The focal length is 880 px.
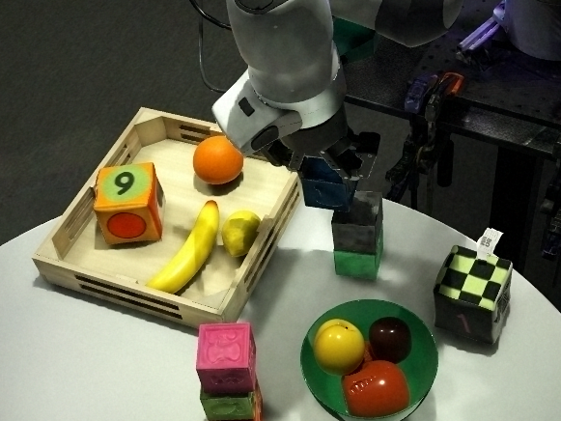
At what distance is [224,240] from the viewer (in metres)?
1.16

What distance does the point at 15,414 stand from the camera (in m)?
1.07

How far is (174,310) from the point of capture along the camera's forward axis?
1.11m

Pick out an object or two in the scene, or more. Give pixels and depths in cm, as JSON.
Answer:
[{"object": "yellow sphere", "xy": [349, 349], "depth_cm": 97.0}, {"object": "pink block", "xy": [230, 371], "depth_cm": 90.1}, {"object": "yellow lemon", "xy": [238, 233], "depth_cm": 114.5}, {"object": "grey block", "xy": [359, 226], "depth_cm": 106.8}, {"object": "orange cube toy", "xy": [140, 210], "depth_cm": 116.4}, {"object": "yellow banana", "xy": [178, 266], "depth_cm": 114.1}]

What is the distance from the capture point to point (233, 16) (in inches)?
29.05

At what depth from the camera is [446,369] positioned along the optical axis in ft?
3.42

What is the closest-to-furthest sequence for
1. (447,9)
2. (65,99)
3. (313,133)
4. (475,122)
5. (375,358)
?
(447,9) → (313,133) → (375,358) → (475,122) → (65,99)

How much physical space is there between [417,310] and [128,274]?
388 mm

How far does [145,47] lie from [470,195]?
44.80 inches

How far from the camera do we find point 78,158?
2.43 metres

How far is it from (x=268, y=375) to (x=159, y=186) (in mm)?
322

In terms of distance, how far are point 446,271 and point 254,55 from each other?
409mm

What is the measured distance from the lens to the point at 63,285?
118.7 centimetres

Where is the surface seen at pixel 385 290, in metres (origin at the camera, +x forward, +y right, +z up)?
(1.126, 0.135, -0.102)

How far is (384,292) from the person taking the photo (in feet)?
3.69

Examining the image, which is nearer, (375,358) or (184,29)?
(375,358)

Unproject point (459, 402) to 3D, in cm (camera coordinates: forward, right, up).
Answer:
(101.3, 20.6, -22.1)

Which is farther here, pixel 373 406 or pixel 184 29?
pixel 184 29
